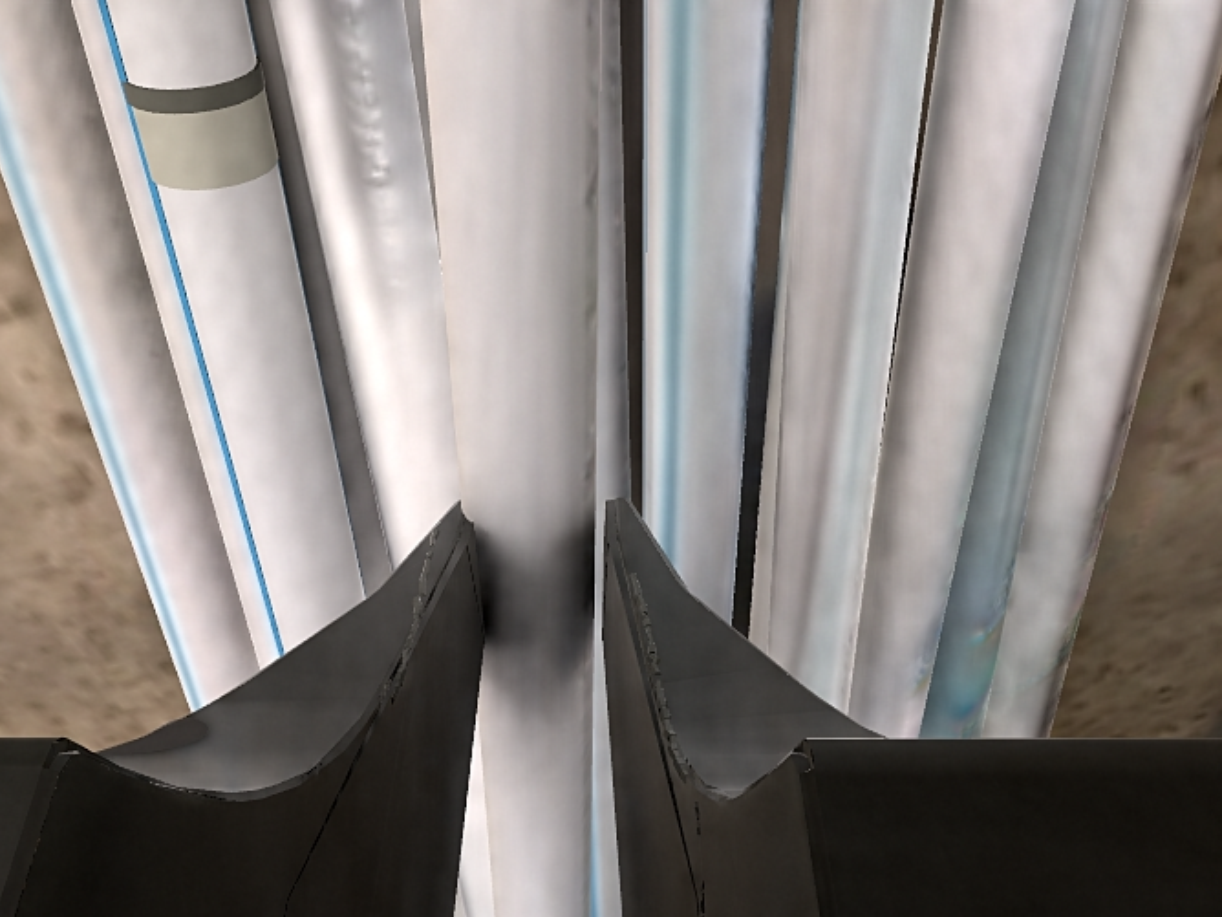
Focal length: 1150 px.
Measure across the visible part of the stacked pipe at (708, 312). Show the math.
Real span: about 1.6 cm
Opposite edges: (644, 312), (753, 312)
Span in pixels = 753 - 644 = 109 px
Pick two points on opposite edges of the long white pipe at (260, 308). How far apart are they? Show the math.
Real span: about 1.7 cm
Opposite edges: (188, 328), (305, 296)
Span in pixels = sqrt((305 - 188)^2 + (328 - 296)^2) = 121 px
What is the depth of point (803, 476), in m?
0.185
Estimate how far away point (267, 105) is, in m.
0.153
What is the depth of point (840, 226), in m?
0.157
